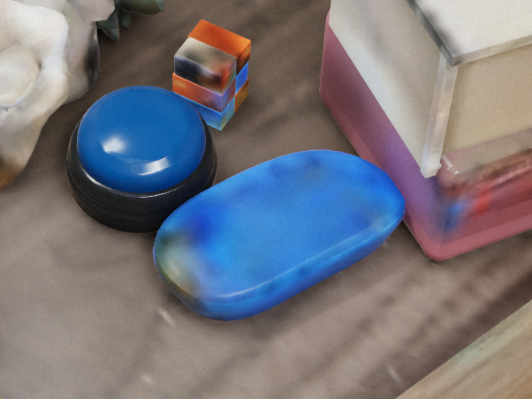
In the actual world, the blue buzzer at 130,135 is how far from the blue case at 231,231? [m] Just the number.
0.081

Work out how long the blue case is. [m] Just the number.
0.148

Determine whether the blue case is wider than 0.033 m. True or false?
True

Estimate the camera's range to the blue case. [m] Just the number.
1.003

